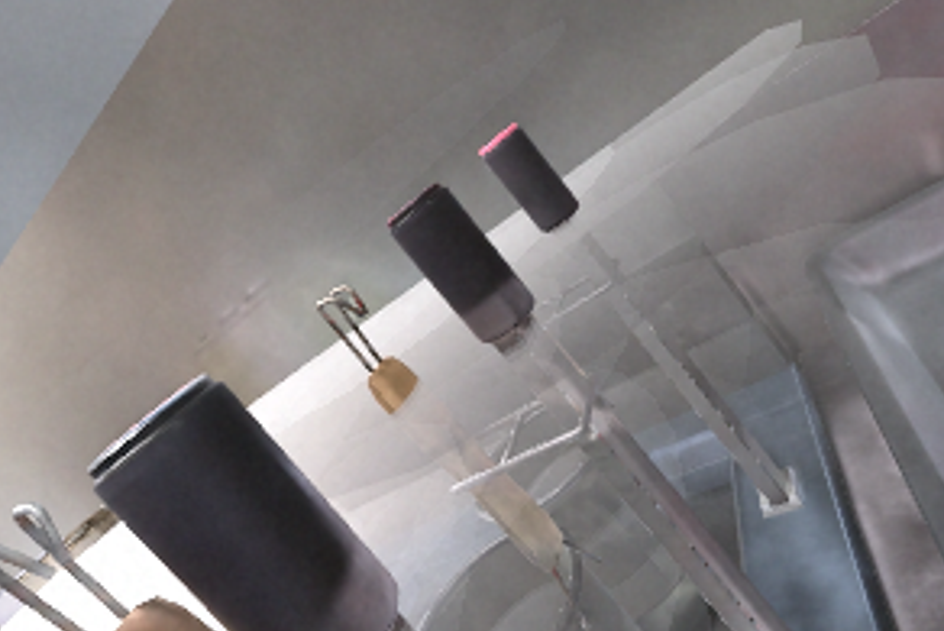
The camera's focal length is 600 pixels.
<question>The black cylinder at (x=473, y=263), length end to end? Use meters.</question>
<answer>It comes to about 0.079 metres.</answer>
<question>What's the distance to the black cylinder at (x=473, y=263) from the camera position? Use meters.</question>
<answer>I'd estimate 0.262 metres.</answer>
<question>Can I get the width of the black cylinder at (x=473, y=263)? Use meters.</question>
<answer>Around 0.032 metres across.</answer>
